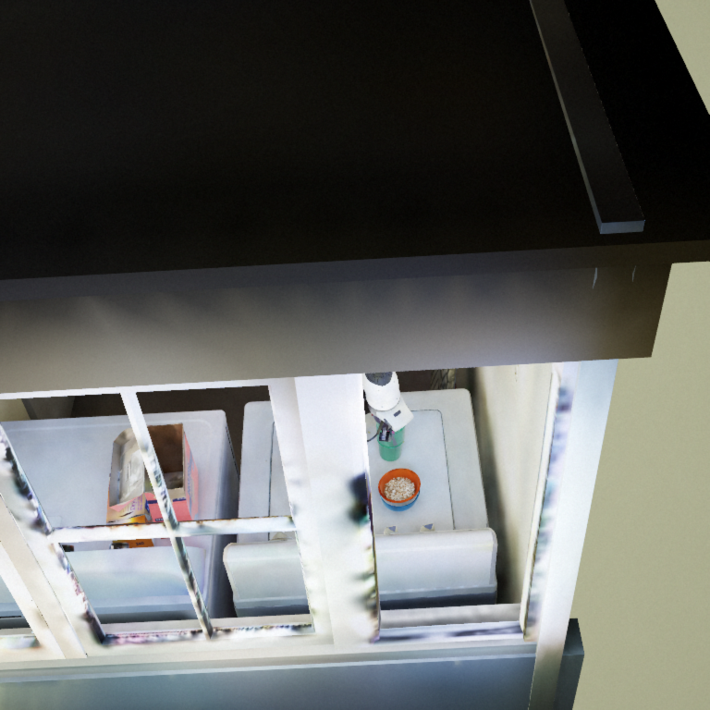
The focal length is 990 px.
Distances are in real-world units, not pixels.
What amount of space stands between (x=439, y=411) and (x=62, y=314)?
1.663 metres

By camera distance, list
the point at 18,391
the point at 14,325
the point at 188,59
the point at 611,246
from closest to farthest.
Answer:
1. the point at 611,246
2. the point at 14,325
3. the point at 18,391
4. the point at 188,59

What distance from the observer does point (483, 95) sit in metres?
1.661

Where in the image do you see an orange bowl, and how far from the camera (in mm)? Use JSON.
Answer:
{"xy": [384, 480], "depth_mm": 2730}

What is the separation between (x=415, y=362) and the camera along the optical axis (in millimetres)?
1578

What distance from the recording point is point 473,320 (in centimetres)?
151.5

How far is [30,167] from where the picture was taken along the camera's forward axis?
5.229 feet

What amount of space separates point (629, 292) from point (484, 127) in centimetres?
35.9

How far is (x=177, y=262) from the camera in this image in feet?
4.632

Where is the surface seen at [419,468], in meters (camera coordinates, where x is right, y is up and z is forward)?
(0.183, -0.323, 2.831)

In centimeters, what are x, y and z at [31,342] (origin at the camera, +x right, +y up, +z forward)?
(-49.7, 1.9, 152.7)

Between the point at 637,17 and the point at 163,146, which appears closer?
the point at 163,146

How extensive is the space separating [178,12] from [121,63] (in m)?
0.199

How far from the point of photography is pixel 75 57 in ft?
5.998

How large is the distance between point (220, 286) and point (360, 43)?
2.080ft

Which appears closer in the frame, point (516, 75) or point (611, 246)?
point (611, 246)

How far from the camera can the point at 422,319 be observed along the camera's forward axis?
151.1 cm

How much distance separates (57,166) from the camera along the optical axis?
5.220ft
